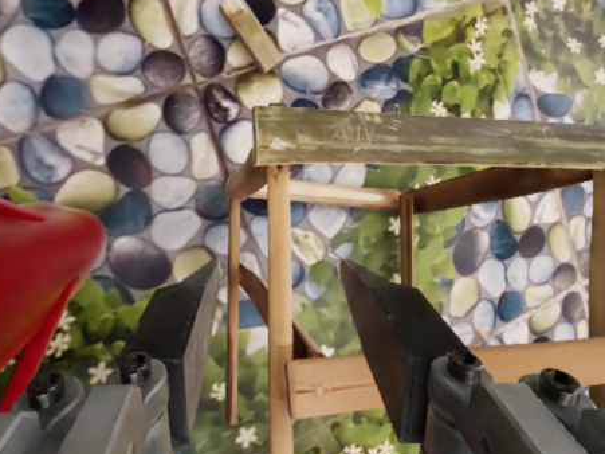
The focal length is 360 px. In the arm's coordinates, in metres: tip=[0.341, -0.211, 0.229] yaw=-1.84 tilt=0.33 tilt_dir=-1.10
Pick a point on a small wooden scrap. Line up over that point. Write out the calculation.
Small wooden scrap: pixel (260, 42)
Going straight down, the gripper lands at: (208, 210)
Error right in the picture ≈ 0.050 m
Error up in the picture ≈ 0.171 m
Picture right, in the arm's axes = (cos(yaw), sin(yaw)) = (cos(-1.84), sin(-1.84)) = (-0.266, -0.964)
Picture up, in the arm's axes = (-sin(yaw), cos(yaw)) = (0.964, -0.266)
Move = error right × picture right + error up × picture up = 0.050 × (-0.266, -0.964) + 0.171 × (0.964, -0.266) = (0.152, -0.094) m
Goal = tip + move = (0.341, -0.211) + (0.152, -0.094) = (0.493, -0.305) m
Distance to move = √(0.152² + (-0.094)²) = 0.179 m
Already lined up (within 0.02 m)? 0.179 ≥ 0.02, so no
